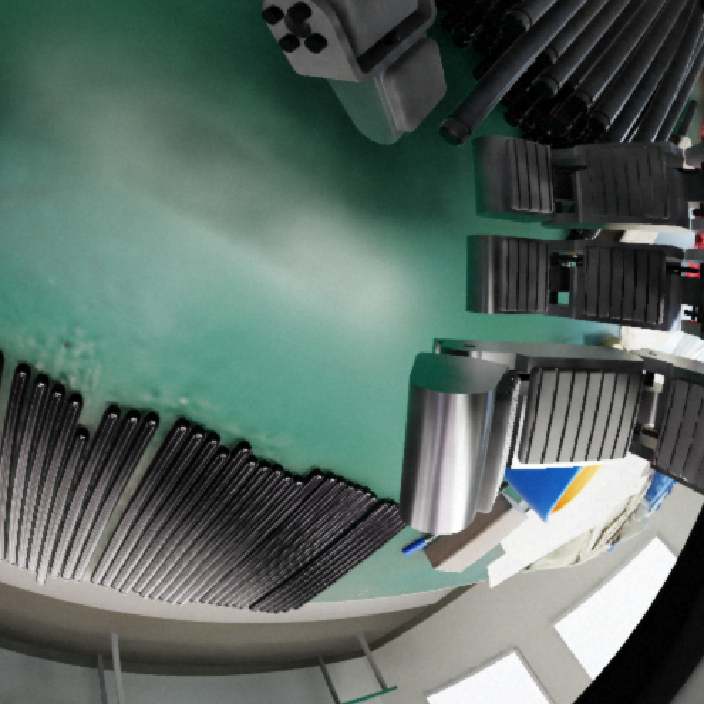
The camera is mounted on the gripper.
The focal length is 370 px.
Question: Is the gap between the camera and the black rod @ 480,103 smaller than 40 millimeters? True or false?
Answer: False

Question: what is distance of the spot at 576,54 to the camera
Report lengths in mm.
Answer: 83 millimeters

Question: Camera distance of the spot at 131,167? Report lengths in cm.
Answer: 9.3 centimeters

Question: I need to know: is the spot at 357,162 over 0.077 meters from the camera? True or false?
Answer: True

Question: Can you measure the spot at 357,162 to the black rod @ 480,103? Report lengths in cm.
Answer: 5.3 centimeters

